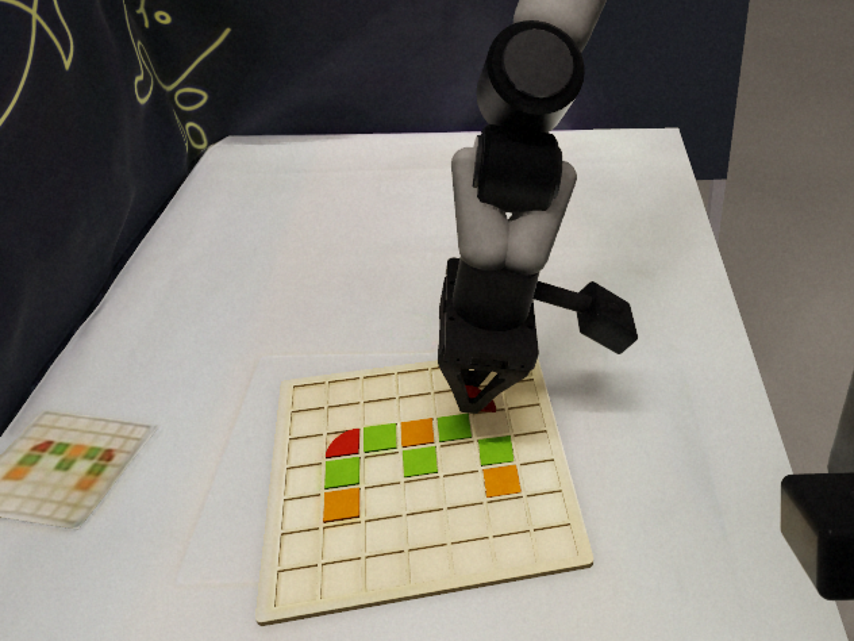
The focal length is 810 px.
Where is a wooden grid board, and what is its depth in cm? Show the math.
Location: (412, 530)
Edge pixels: (267, 504), (564, 451)
Span in the image = √((564 - 267)² + (504 - 451)²) = 302 px
Physical span ≈ 22.3 cm
Depth = focal length · physical span / span in the image = 810 · 22.3 / 302 = 59.8 cm
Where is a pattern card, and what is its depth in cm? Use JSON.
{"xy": [64, 468], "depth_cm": 63.1}
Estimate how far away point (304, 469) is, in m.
0.619
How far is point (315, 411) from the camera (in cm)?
66.7
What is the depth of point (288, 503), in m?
0.595
